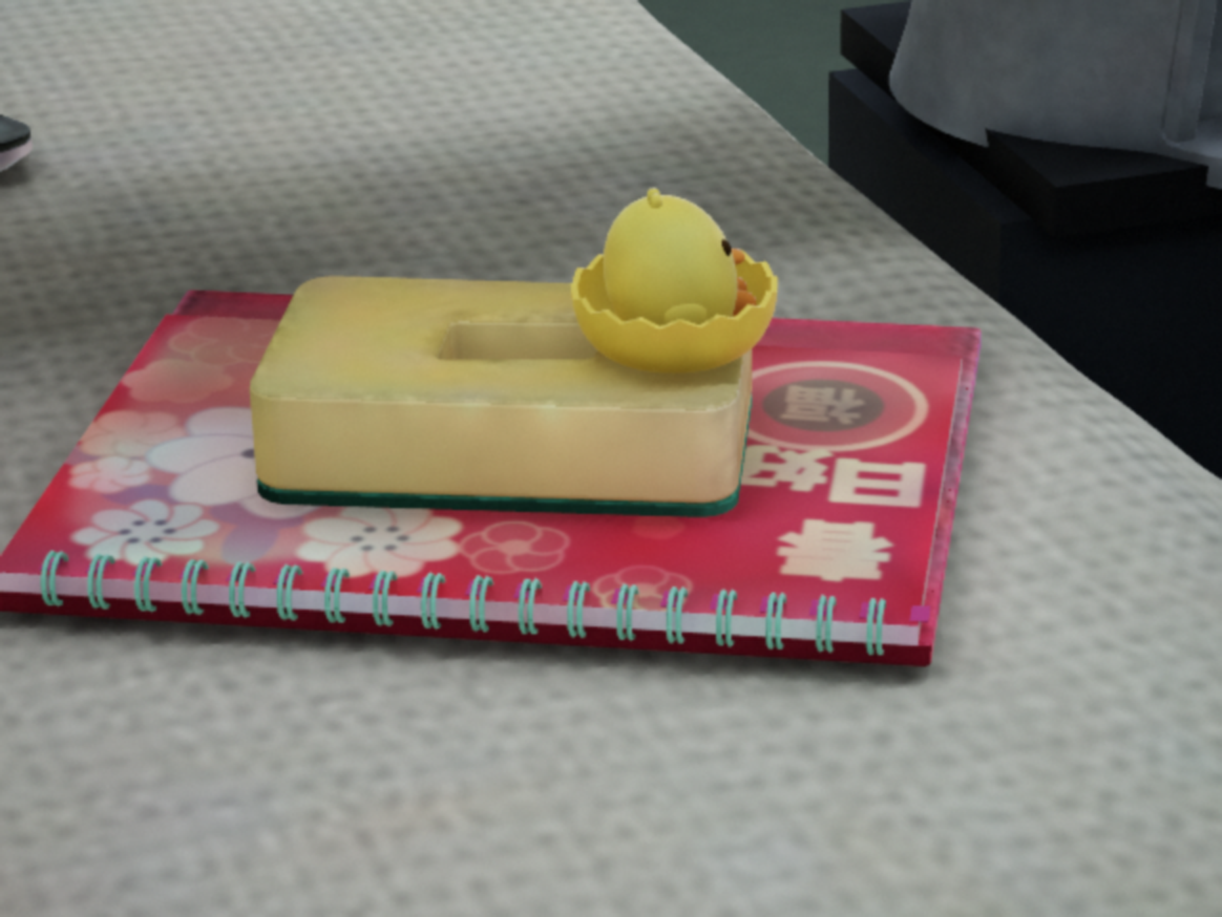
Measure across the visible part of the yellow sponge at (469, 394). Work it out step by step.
Real size: about 11.4 cm
Edge pixels: (250, 388), (751, 403)
Size in pixels = sqrt((751 - 250)^2 + (403 - 388)^2) = 501 px
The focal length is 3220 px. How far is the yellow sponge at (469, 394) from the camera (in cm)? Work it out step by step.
Distance = focal length * real size / size in pixels = 3220 * 11.4 / 501 = 73.3 cm
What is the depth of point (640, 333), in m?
0.72
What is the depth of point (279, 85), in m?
1.04
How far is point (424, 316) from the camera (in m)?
0.77
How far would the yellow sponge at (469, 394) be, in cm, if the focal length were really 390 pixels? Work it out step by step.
Distance = focal length * real size / size in pixels = 390 * 11.4 / 501 = 8.9 cm
